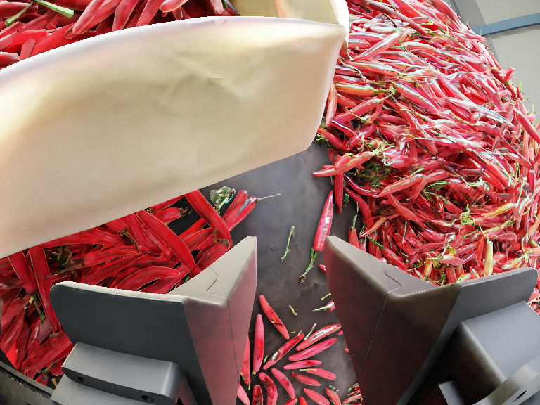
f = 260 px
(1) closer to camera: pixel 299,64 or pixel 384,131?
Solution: pixel 299,64
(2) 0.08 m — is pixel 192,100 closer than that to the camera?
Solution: nope
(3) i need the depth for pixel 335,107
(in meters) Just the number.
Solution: 0.424
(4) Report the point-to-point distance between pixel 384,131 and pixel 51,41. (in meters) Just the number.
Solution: 0.492
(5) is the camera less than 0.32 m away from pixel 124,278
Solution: yep
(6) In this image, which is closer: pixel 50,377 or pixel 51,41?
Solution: pixel 51,41
